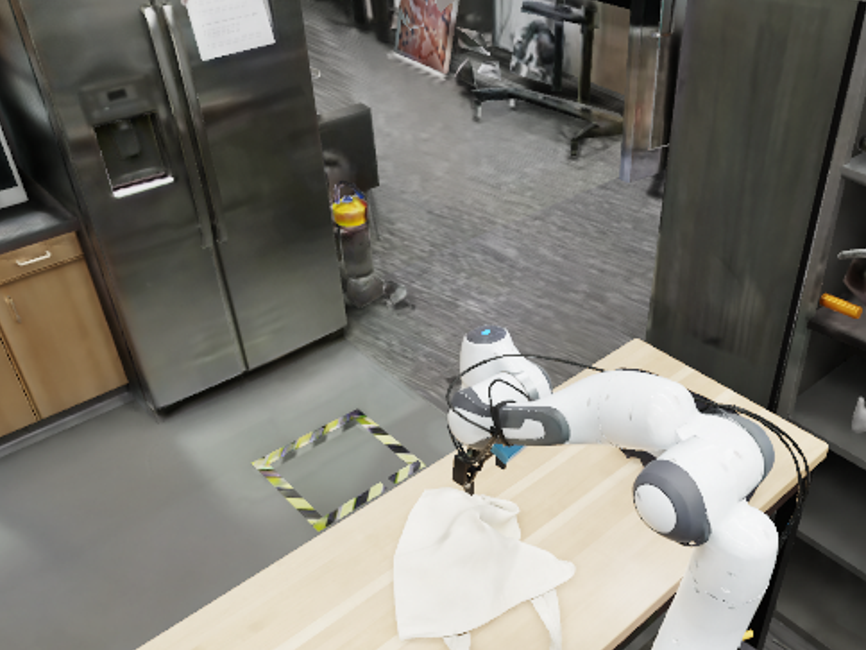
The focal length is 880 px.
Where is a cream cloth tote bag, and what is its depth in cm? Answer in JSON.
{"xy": [451, 534], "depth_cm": 172.8}
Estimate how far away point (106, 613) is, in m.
2.87
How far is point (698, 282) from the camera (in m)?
2.42
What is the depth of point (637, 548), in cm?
180.7
